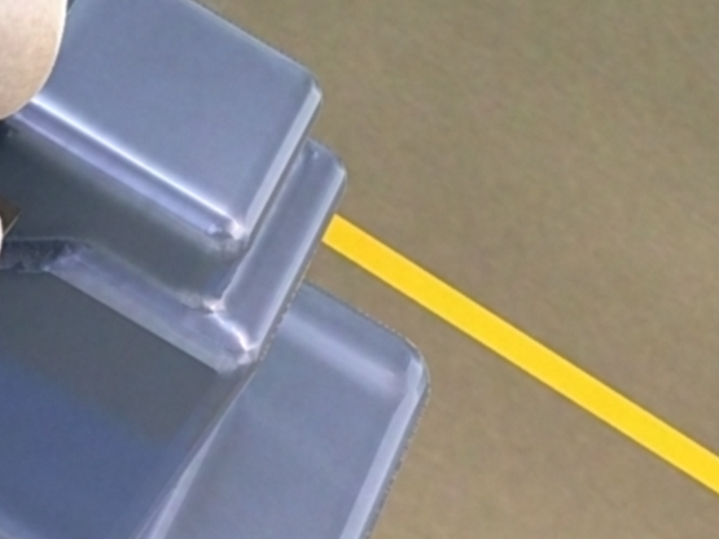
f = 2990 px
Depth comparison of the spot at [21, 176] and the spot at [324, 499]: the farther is the spot at [324, 499].
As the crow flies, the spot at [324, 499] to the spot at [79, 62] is 0.53 m.
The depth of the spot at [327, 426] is 2.48 m.
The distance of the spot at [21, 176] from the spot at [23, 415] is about 0.21 m.
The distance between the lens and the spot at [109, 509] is 2.20 m.
